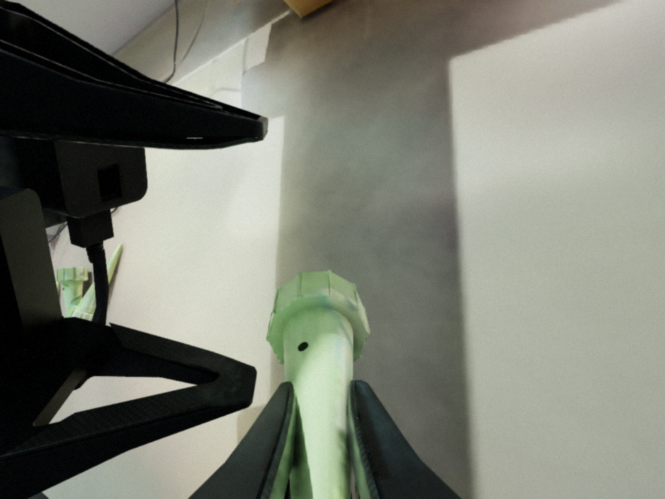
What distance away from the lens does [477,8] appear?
221mm

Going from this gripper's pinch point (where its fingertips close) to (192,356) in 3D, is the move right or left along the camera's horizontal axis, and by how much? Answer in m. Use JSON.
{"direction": "left", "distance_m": 0.044}

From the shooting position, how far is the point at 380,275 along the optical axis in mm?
226

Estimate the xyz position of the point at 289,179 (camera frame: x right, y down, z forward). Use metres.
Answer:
(-0.033, -0.053, 0.290)

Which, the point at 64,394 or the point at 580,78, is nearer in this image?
the point at 64,394

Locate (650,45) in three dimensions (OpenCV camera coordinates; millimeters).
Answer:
(138, -88, 167)

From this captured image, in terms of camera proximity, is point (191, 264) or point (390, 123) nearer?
point (390, 123)

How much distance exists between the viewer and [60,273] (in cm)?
45.2

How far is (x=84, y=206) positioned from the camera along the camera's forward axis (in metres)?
0.16

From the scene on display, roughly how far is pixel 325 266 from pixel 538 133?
141mm

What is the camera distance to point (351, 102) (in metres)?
0.27

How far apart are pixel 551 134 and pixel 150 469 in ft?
1.25

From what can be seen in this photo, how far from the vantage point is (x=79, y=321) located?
145 millimetres

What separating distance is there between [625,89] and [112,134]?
201mm

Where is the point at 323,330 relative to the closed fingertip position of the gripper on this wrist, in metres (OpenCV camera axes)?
(0.001, -0.017, 0.009)

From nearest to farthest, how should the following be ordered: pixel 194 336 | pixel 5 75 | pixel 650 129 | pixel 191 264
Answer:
pixel 5 75 < pixel 650 129 < pixel 194 336 < pixel 191 264

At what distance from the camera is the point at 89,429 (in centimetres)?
10.0

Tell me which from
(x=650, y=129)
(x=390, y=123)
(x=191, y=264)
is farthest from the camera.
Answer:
(x=191, y=264)

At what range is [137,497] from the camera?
12.95 inches

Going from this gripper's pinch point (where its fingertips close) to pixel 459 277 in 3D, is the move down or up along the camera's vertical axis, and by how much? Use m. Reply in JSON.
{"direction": "up", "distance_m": 0.024}

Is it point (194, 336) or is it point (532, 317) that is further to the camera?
point (194, 336)

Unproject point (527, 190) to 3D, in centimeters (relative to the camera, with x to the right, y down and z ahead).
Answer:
(9.4, -2.8, 18.6)

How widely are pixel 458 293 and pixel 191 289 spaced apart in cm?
23.6

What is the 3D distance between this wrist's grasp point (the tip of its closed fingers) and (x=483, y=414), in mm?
116

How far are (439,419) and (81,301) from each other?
0.40 metres

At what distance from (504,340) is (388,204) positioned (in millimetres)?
99

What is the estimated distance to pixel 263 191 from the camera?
30.6 centimetres
